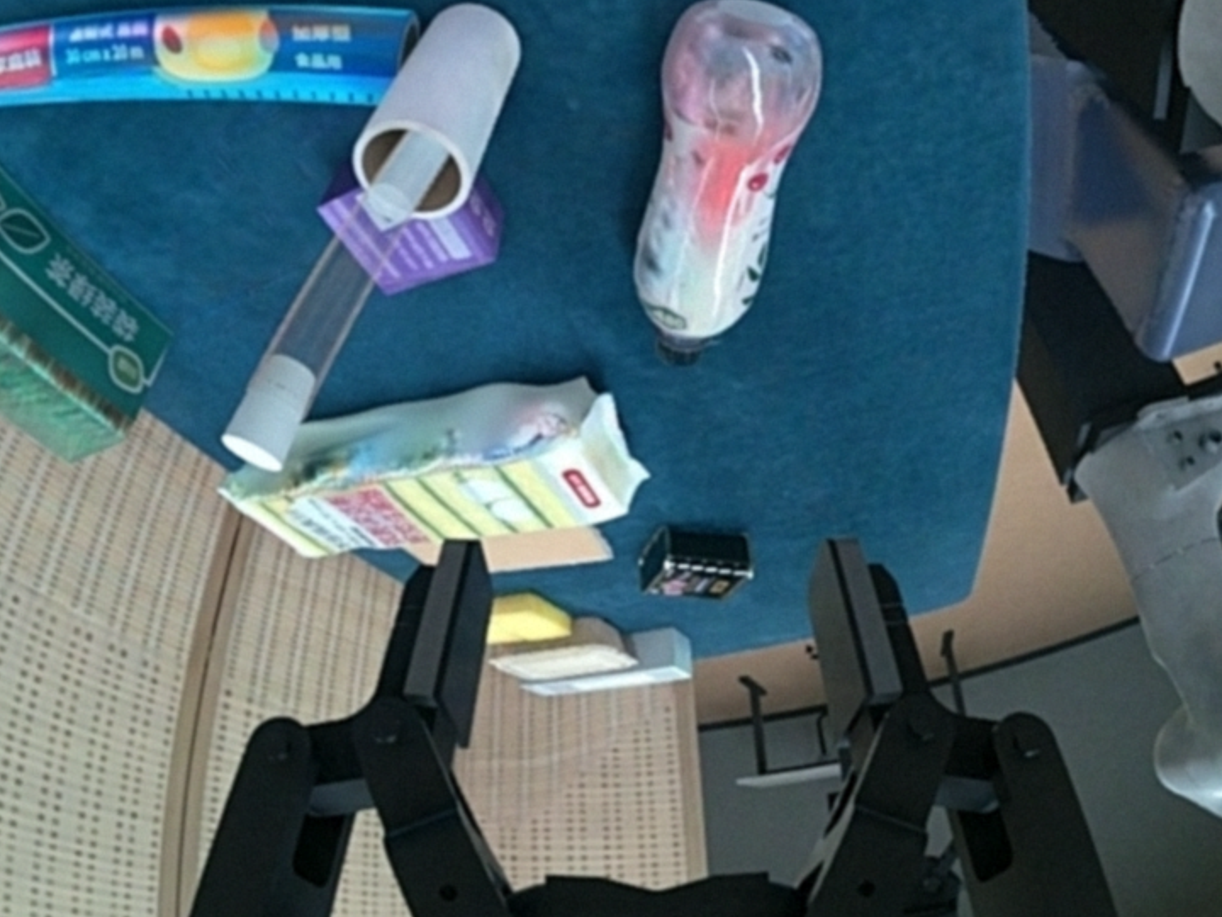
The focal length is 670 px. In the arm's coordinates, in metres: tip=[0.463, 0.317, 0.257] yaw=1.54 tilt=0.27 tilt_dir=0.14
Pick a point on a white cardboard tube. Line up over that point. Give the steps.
White cardboard tube: pixel (460, 90)
Going straight down, the gripper lands at: (620, 52)
Gap right in the picture ≈ -0.061 m
Gap up in the picture ≈ 0.019 m, after correcting for the viewing angle (in raw pixels, the point is below the landing spot)
Picture right, in the arm's axes = (cos(yaw), sin(yaw)) = (cos(1.54), sin(1.54)) = (0.031, 1.000)
Picture up, in the arm's axes = (-sin(yaw), cos(yaw)) = (-1.000, 0.031)
Move = gap right × picture right + gap up × picture up = -0.061 × (0.031, 1.000) + 0.019 × (-1.000, 0.031) = (-0.021, -0.060) m
New position = tip + move = (0.463, 0.317) + (-0.021, -0.060) = (0.442, 0.257) m
Distance to move = √((-0.021)² + (-0.060)²) = 0.064 m
Already lined up (within 0.02 m)? 0.064 ≥ 0.02, so no
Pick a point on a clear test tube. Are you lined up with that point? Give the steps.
Clear test tube: pixel (381, 219)
Going straight down, the gripper lands at: (620, 52)
Gap right in the picture ≈ -0.085 m
Gap up in the picture ≈ -0.003 m
Picture right, in the arm's axes = (cos(yaw), sin(yaw)) = (cos(1.54), sin(1.54)) = (0.031, 1.000)
Picture up, in the arm's axes = (-sin(yaw), cos(yaw)) = (-1.000, 0.031)
Move = gap right × picture right + gap up × picture up = -0.085 × (0.031, 1.000) + (-0.003) × (-1.000, 0.031) = (0.000, -0.085) m
New position = tip + move = (0.463, 0.317) + (0.000, -0.085) = (0.463, 0.232) m
Distance to move = √(0.000² + (-0.085)²) = 0.085 m
Lined up (within 0.02 m)? 0.085 ≥ 0.02, so no
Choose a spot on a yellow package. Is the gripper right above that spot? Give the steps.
Yellow package: pixel (325, 501)
Going straight down, the gripper lands at: (620, 52)
Gap right in the picture ≈ -0.235 m
Gap up in the picture ≈ -0.293 m
Picture right, in the arm's axes = (cos(yaw), sin(yaw)) = (cos(1.54), sin(1.54)) = (0.031, 1.000)
Picture up, in the arm's axes = (-sin(yaw), cos(yaw)) = (-1.000, 0.031)
Move = gap right × picture right + gap up × picture up = -0.235 × (0.031, 1.000) + (-0.293) × (-1.000, 0.031) = (0.286, -0.244) m
New position = tip + move = (0.463, 0.317) + (0.286, -0.244) = (0.749, 0.073) m
Distance to move = √(0.286² + (-0.244)²) = 0.376 m
Lined up (within 0.02 m)? 0.376 ≥ 0.02, so no
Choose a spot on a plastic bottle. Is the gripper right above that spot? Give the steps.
Plastic bottle: pixel (732, 97)
Going straight down, the gripper lands at: (620, 52)
Gap right in the picture ≈ 0.043 m
Gap up in the picture ≈ 0.007 m, after correcting for the viewing angle (in raw pixels, the point is below the landing spot)
Picture right, in the arm's axes = (cos(yaw), sin(yaw)) = (cos(1.54), sin(1.54)) = (0.031, 1.000)
Picture up, in the arm's axes = (-sin(yaw), cos(yaw)) = (-1.000, 0.031)
Move = gap right × picture right + gap up × picture up = 0.043 × (0.031, 1.000) + 0.007 × (-1.000, 0.031) = (-0.006, 0.043) m
New position = tip + move = (0.463, 0.317) + (-0.006, 0.043) = (0.457, 0.360) m
Distance to move = √((-0.006)² + 0.043²) = 0.043 m
Lined up (within 0.02 m)? 0.043 ≥ 0.02, so no
